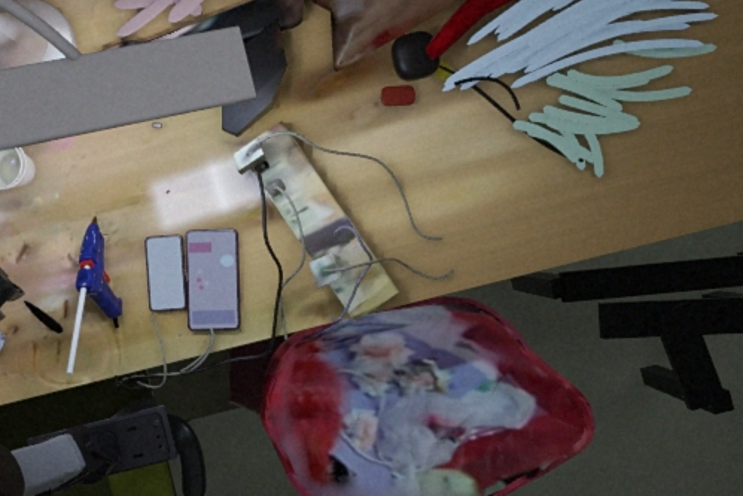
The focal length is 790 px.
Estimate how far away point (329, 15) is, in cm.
119.0
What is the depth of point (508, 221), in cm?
117.4
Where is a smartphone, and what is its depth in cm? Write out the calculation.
Pixel: (212, 264)
Opposite edges: (213, 229), (213, 330)
Span in pixels = 330 - 229 = 101 px
True span ≈ 15.0 cm
Depth = focal length × true span / span in pixels = 790 × 15.0 / 101 = 117.3 cm
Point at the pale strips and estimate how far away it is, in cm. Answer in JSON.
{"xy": [563, 30], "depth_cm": 115.3}
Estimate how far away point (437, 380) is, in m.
1.476
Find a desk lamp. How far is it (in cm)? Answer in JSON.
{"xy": [20, 103], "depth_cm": 78.9}
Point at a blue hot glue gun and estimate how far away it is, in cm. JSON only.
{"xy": [112, 306], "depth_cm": 114.7}
